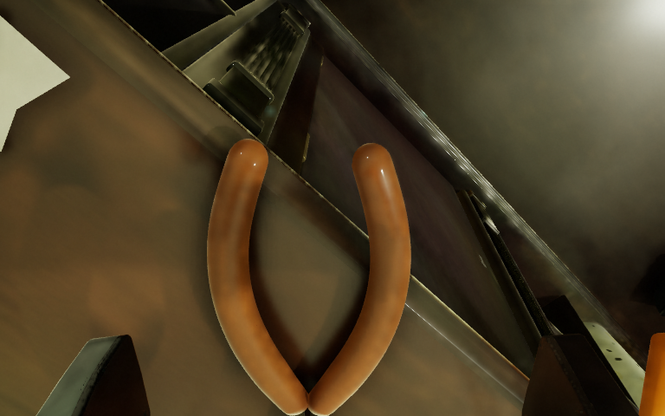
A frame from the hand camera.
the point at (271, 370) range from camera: 5.1 in.
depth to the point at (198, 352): 5.5 in.
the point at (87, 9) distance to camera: 3.8 in.
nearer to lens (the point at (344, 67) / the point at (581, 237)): The point at (344, 67).
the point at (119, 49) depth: 3.9 in.
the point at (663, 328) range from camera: 18.3 in.
